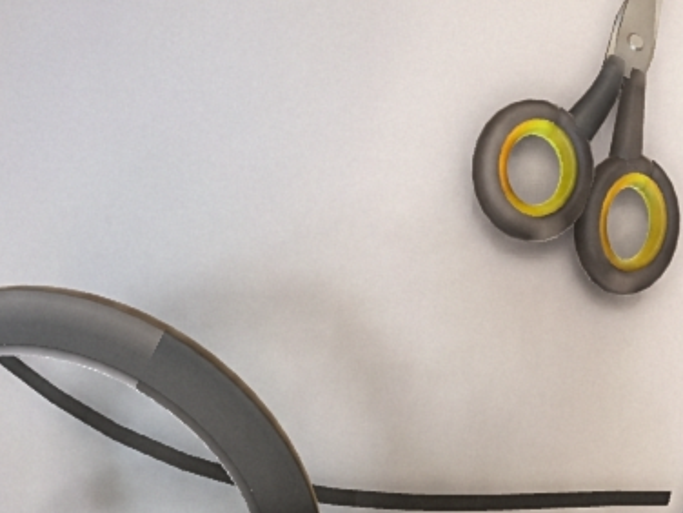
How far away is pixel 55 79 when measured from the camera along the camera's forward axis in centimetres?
15.9

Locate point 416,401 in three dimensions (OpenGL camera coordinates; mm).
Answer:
(22, -41, -160)

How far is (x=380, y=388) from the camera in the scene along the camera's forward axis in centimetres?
16.0

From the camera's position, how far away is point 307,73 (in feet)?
0.53

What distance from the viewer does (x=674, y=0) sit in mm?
171

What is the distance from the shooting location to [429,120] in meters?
0.16

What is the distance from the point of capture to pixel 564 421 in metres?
0.16

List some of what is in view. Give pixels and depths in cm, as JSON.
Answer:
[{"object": "dark grey strip", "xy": [662, 497], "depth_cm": 16.1}, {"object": "scissors", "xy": [625, 64], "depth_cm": 16.2}]

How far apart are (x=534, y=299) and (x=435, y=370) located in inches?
1.42

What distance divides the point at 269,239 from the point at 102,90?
2.71 inches

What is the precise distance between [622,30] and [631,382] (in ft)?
0.36

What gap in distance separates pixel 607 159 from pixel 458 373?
7.8 centimetres

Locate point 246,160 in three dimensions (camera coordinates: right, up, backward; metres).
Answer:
(-0.027, 0.027, -0.161)

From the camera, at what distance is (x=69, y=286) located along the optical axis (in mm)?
156

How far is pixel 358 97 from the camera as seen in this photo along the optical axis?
16.3 centimetres
